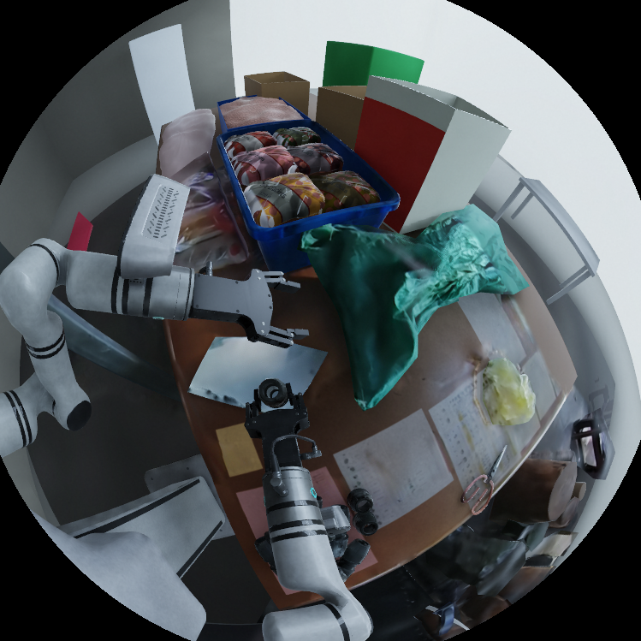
Which of these two is further from the camera: the green plastic bag at (394, 292), the spot at (315, 575)?
The green plastic bag at (394, 292).
From where the camera stands, is the spot at (365, 275) or the spot at (84, 409) closer?
The spot at (84, 409).
How much greater is the camera distance to the spot at (279, 412) than to the spot at (287, 560)?
Approximately 175 millimeters.
whether the spot at (358, 399) is farther from the viewer than the spot at (296, 499)
Yes.
Report the point-to-point distance between the green plastic bag at (394, 292) and the spot at (279, 412).
Approximately 274 millimeters.
